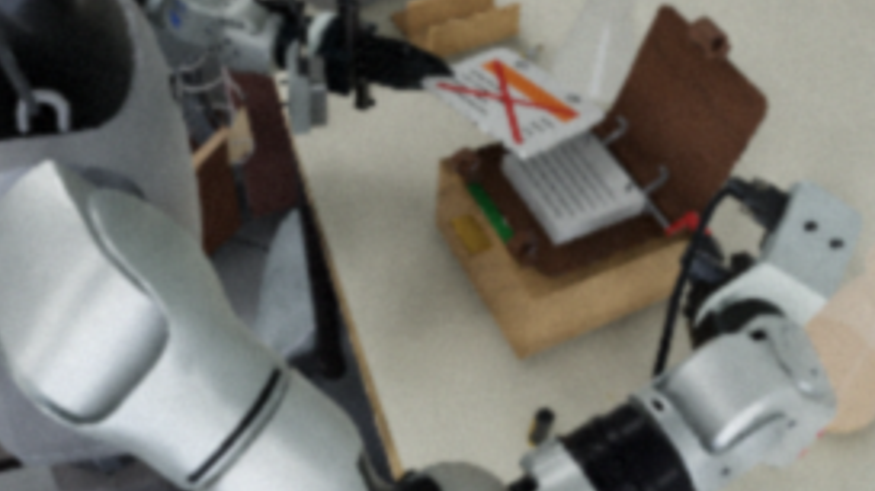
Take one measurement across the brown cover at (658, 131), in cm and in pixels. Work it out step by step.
True size: about 19.8 cm
Edges: (512, 235), (740, 73)
Size in pixels = sqrt((740 - 512)^2 + (235 - 73)^2) = 280 px
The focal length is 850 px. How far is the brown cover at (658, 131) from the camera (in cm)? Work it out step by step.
Distance = focal length * true size / size in pixels = 850 * 19.8 / 280 = 60.1 cm
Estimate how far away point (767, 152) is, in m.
0.782
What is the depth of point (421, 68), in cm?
63.7
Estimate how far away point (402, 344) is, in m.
0.633
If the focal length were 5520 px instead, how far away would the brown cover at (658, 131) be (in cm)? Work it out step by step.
Distance = focal length * true size / size in pixels = 5520 * 19.8 / 280 = 390.3 cm
